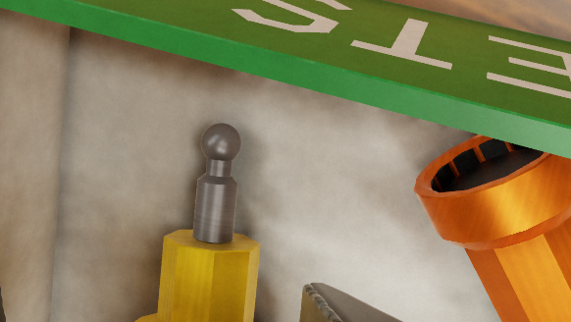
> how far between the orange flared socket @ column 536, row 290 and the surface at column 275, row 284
Somewhere around 2.5 in.
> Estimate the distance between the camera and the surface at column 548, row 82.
Close to 4.3 in.
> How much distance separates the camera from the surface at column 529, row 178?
Maybe 4.6 in.
